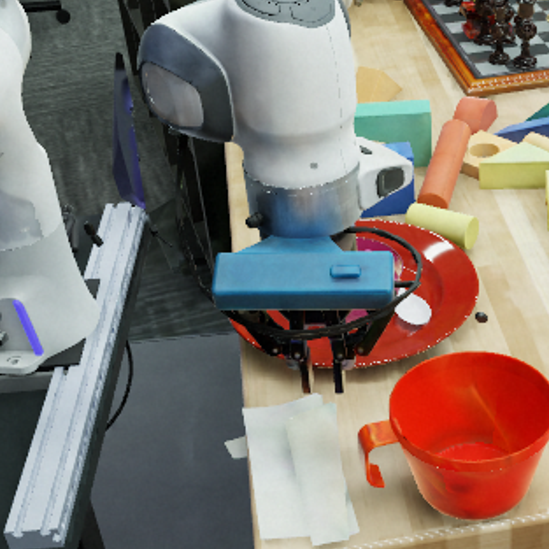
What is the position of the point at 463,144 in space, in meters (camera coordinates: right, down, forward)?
(0.227, -0.156, 1.318)

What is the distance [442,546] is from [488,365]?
154mm

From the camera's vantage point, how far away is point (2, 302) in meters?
1.270

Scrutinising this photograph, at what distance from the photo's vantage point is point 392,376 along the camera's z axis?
1041mm

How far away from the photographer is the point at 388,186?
862 mm

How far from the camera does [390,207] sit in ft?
4.172

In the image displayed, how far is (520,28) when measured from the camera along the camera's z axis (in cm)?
149.9

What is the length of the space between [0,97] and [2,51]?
0.058m

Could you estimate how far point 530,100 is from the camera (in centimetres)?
148.6

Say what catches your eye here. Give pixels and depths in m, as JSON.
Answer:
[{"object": "red container", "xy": [509, 420], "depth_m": 0.924}, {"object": "white napkin", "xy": [302, 469], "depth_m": 0.931}]

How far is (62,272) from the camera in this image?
1295mm

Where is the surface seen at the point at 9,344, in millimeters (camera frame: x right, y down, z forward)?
(-296, 80, 1304)

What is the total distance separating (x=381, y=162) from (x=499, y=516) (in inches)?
11.79

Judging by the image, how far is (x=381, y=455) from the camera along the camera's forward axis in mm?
955
